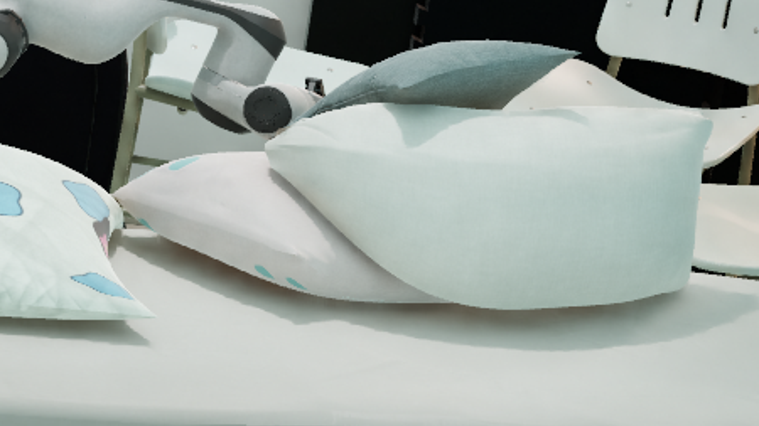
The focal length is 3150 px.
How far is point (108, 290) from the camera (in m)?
3.97
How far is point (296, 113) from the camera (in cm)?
461.0
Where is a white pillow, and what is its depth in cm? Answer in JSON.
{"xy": [520, 213], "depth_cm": 415.9}
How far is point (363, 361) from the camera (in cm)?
399.1
